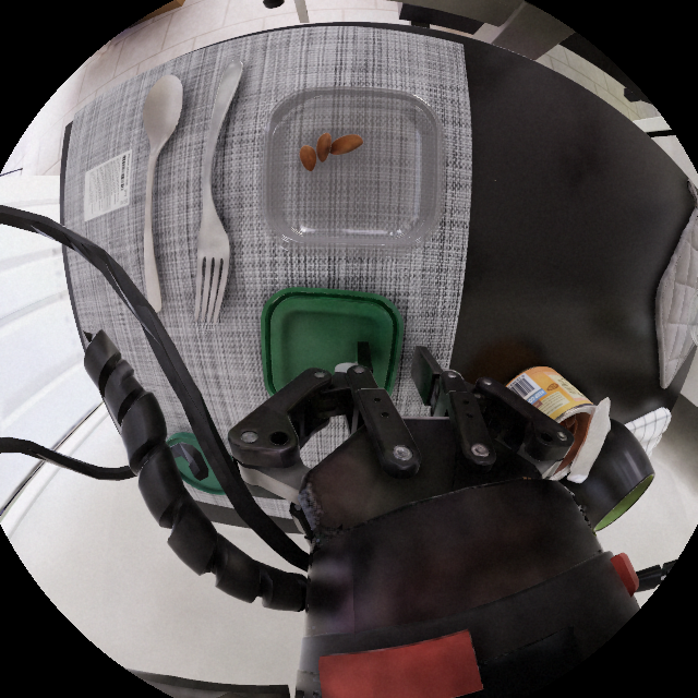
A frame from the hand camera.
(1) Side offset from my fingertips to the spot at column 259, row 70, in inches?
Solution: It's 3.3 inches to the left.
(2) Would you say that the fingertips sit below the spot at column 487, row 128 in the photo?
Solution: Yes.
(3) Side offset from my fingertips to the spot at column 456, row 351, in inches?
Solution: It's 1.9 inches to the right.
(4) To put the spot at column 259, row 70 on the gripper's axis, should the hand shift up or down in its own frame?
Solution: Shift up.
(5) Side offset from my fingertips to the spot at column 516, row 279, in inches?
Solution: It's 3.5 inches to the right.
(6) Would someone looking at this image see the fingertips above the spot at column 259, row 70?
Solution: No.
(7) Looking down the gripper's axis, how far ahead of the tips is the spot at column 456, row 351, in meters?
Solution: I'd say 0.008 meters.
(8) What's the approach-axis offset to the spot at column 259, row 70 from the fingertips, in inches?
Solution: About 0.2 inches, forward only.
